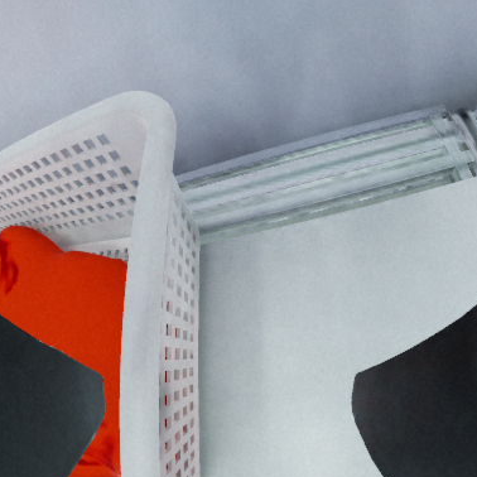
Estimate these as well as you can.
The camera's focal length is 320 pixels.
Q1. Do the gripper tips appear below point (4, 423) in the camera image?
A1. No.

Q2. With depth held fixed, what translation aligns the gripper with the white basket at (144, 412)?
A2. 2.5 centimetres left and 2.3 centimetres down.

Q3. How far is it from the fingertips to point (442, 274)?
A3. About 15.4 centimetres.

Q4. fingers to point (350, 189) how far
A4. About 17.7 centimetres.

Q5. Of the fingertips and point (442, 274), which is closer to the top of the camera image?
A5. Point (442, 274).

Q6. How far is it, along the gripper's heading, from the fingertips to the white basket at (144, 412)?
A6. About 1.1 centimetres.

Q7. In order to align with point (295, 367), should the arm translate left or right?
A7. Right.

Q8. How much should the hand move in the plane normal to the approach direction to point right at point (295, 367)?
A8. 3.8 centimetres right and 5.8 centimetres down.

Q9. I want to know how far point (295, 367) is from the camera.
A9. About 16.4 centimetres.

